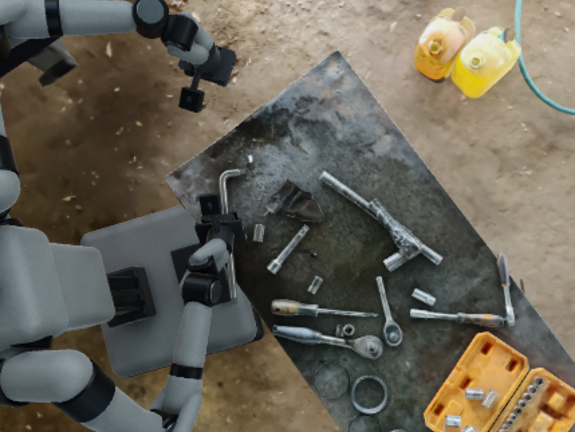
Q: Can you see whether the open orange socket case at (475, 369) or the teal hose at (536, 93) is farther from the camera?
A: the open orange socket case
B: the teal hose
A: B: the teal hose
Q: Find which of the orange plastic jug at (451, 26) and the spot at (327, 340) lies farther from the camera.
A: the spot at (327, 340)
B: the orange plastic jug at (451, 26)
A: B: the orange plastic jug at (451, 26)
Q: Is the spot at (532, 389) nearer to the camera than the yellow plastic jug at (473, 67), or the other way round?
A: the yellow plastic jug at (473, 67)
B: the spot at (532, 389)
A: B: the spot at (532, 389)
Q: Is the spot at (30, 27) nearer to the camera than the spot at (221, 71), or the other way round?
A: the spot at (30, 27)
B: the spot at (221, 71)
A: A: the spot at (30, 27)
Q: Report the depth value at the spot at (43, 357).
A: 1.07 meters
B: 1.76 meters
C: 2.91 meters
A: A: 1.07 meters
